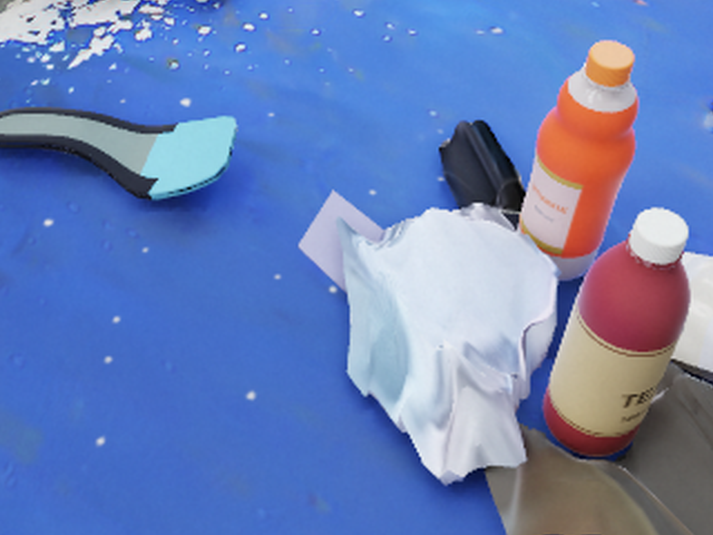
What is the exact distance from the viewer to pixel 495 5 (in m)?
1.184

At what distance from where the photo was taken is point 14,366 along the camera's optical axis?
865mm

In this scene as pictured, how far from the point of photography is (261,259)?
0.949 meters

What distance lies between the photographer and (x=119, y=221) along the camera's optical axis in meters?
0.963

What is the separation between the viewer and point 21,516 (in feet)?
2.595

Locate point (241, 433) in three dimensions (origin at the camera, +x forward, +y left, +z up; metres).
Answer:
(0.846, 0.081, -0.116)

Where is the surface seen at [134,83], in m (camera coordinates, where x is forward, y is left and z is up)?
(1.073, 0.203, 0.168)

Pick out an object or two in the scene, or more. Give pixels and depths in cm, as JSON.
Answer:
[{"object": "orange bottle", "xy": [591, 114], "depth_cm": 82.9}, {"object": "crumpled white sheet", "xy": [469, 281], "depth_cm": 91.7}]

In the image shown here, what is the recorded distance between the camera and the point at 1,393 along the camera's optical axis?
33.45 inches

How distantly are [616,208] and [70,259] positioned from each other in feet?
1.483

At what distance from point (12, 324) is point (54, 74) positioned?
288 mm

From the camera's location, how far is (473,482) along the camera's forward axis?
0.838 metres

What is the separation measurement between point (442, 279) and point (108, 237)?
0.269 metres

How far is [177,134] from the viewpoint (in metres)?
0.998
